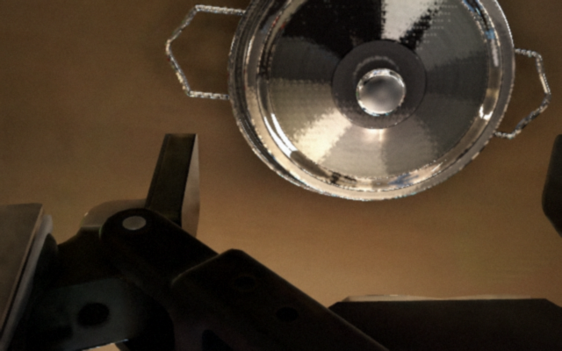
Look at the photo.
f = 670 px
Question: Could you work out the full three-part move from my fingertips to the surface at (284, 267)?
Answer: left 1.8 centimetres, down 11.6 centimetres and forward 10.4 centimetres

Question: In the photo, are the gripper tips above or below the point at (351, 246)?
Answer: above

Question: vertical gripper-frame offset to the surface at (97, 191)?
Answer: down 7.3 centimetres

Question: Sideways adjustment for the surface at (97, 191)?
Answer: left 10.2 centimetres

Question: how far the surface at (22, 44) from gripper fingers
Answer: around 16.3 centimetres

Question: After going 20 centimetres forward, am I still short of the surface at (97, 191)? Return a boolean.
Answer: false

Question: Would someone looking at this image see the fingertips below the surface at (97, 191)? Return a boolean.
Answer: false

